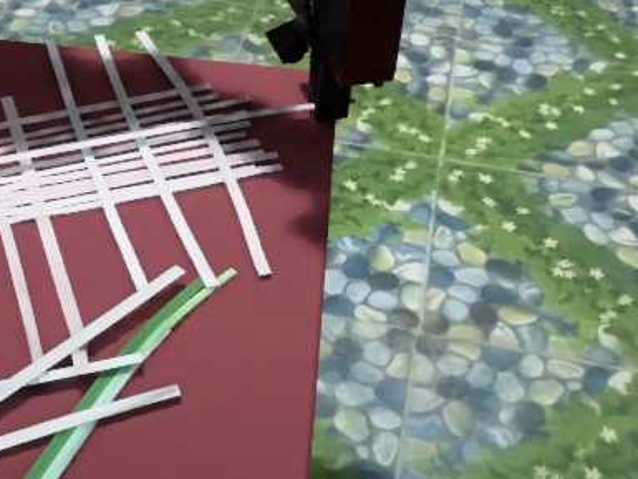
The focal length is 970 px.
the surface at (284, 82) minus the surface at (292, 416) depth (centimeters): 27.3
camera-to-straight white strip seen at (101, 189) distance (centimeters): 74.0
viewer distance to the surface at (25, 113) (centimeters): 81.1
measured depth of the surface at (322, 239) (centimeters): 72.5
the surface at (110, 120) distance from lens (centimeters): 81.1
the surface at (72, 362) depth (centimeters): 62.1
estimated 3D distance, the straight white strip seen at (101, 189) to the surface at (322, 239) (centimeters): 17.3
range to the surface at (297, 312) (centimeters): 66.8
